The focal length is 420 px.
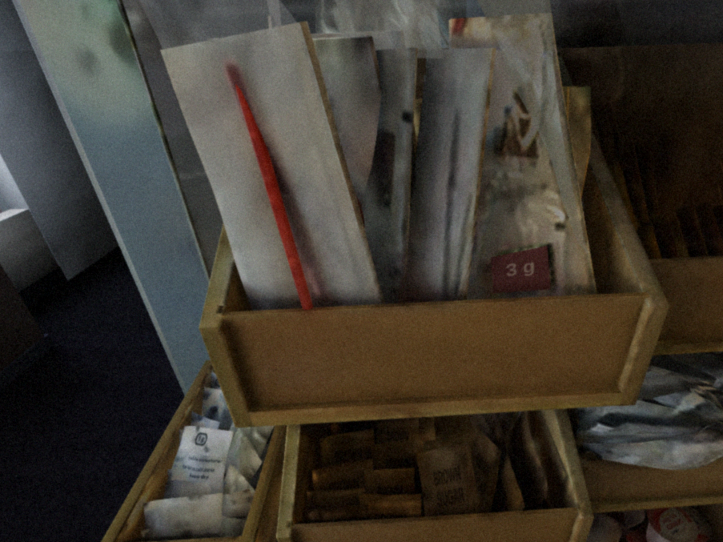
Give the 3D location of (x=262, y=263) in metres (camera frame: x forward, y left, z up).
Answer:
(0.155, 0.033, 0.001)

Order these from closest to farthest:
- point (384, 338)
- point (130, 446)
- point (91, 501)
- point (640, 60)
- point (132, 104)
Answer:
point (384, 338) → point (640, 60) → point (132, 104) → point (91, 501) → point (130, 446)

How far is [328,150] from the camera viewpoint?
11.8 centimetres

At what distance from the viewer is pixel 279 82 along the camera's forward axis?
112 mm

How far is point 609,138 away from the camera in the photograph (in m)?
0.22

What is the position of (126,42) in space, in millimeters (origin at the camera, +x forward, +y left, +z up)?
(330, 156, 151)

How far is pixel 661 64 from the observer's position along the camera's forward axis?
10.38 inches

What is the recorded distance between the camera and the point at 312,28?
0.31 m

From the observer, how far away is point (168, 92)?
1.106 feet

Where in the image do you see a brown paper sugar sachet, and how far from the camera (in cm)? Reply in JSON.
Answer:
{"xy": [452, 462], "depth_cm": 22.7}

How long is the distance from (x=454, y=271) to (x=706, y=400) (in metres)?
0.19

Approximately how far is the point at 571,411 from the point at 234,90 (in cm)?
23.9

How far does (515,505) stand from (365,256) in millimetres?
172

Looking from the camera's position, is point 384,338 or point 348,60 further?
point 384,338

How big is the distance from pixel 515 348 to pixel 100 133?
351 millimetres

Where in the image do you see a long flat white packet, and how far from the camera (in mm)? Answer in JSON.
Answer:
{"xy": [235, 45], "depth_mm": 112}

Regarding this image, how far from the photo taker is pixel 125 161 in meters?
0.37

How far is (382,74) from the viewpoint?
129 mm
